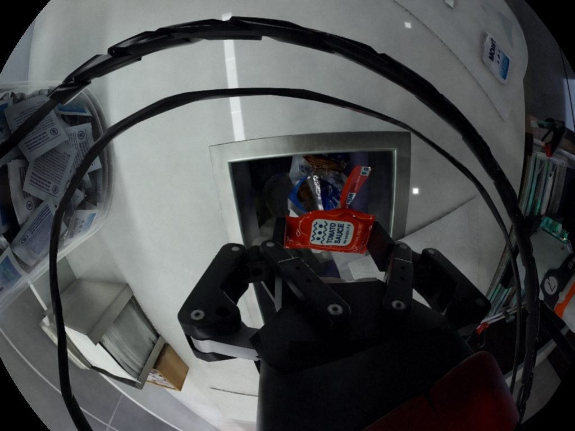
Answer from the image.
Question: Is the grey napkin holder seen at 104,305 in front of the spot at 163,76, as seen from the camera?
Answer: No.

Question: How far from the camera would you say the blue white wipe sachet seen at 485,63 is?
Answer: Depth: 12.7 centimetres.

Question: Which is further off, the red sachet seen at 351,234 or the spot at 253,430?
Answer: the spot at 253,430

